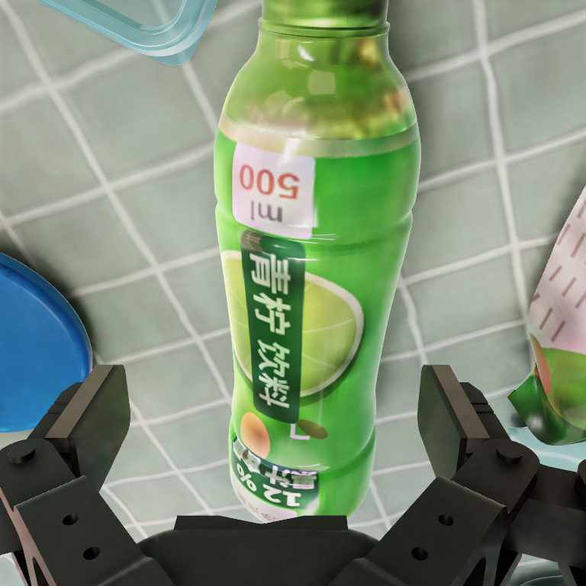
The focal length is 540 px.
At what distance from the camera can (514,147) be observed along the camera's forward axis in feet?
0.656

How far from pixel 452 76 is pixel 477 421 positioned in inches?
4.78

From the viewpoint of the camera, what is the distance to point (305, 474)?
20.8 cm

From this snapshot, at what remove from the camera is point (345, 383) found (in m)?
0.187

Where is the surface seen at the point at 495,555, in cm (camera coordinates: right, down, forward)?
(3.6, 4.7, 9.6)

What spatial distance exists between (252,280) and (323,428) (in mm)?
66

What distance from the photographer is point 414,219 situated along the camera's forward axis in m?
0.215

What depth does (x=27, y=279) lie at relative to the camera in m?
0.219

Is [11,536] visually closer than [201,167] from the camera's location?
Yes

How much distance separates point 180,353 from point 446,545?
0.187 metres

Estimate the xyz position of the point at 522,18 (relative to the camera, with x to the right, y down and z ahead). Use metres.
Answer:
(0.075, -0.089, 0.176)

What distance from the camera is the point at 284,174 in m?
0.142

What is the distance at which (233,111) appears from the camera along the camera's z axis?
0.489ft

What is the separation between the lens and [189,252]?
225 millimetres

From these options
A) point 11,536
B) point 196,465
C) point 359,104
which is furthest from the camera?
point 196,465

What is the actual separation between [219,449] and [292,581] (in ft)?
0.685

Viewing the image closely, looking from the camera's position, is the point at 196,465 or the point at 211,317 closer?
the point at 211,317
